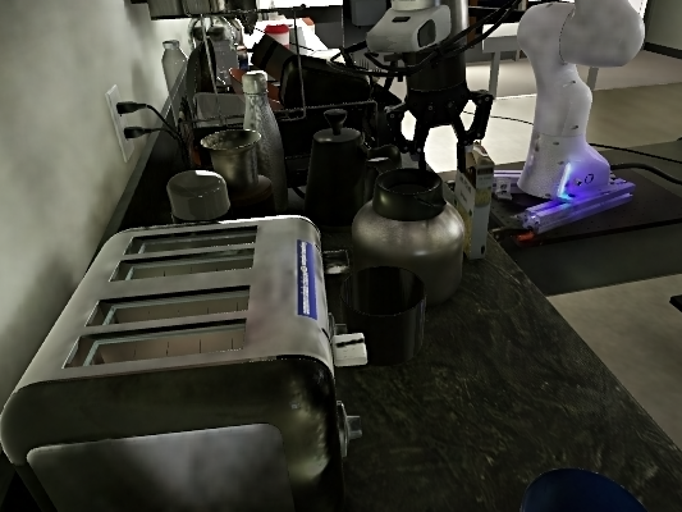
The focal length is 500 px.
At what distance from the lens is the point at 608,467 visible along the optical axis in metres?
0.486

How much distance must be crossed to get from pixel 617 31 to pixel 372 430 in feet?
2.729

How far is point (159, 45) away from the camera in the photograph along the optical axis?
1.404 meters

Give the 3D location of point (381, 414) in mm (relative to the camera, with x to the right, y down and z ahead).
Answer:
(46, 176, 560)

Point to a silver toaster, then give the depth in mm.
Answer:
[227,353], 382 mm

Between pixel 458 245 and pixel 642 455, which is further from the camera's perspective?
pixel 458 245

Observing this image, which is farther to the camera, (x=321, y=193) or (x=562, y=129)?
(x=562, y=129)

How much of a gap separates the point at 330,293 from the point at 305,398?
0.397 m

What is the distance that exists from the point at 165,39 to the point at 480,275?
125.2 cm

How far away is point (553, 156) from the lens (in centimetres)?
108.1

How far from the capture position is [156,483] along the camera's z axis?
0.387 metres

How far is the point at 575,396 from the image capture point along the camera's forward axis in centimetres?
56.4

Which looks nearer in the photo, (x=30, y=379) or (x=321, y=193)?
(x=30, y=379)

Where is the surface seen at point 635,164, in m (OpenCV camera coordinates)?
(0.684, -0.212, 1.150)

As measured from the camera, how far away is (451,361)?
622 mm

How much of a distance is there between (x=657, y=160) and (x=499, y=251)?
2.912 ft

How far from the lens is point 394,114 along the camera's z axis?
25.14 inches

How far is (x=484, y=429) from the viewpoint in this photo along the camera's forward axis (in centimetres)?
53.4
